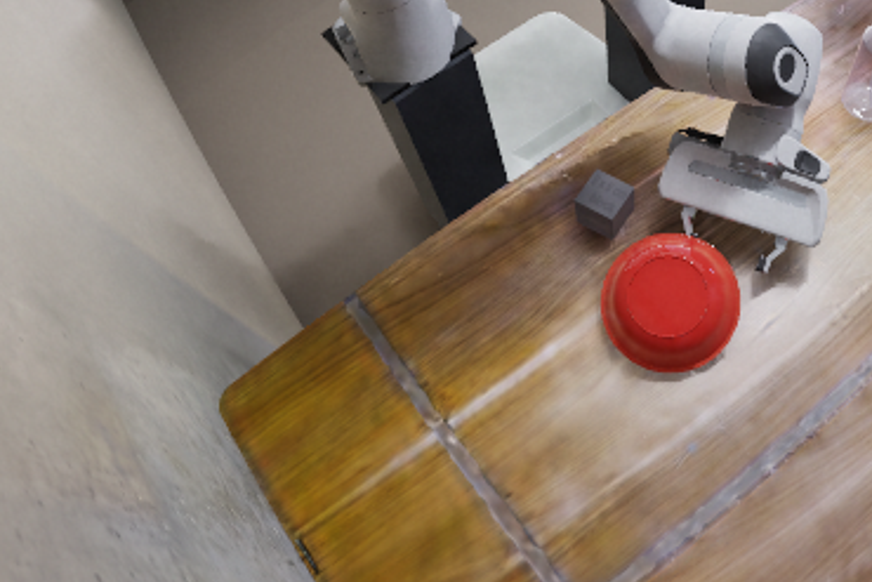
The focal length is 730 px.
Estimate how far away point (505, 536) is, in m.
0.80
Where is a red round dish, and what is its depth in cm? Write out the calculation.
Location: (682, 286)
Edge pixels: (600, 302), (740, 302)
Size in the image = 740 - 600 = 140 px
True size ≈ 16.1 cm
Depth = focal length × true size / size in the image = 730 × 16.1 / 140 = 84.0 cm
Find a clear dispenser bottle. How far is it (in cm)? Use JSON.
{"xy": [870, 78], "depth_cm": 83.1}
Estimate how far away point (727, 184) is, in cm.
80.6
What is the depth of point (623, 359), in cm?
84.8
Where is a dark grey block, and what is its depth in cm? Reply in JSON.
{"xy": [597, 199], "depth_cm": 85.8}
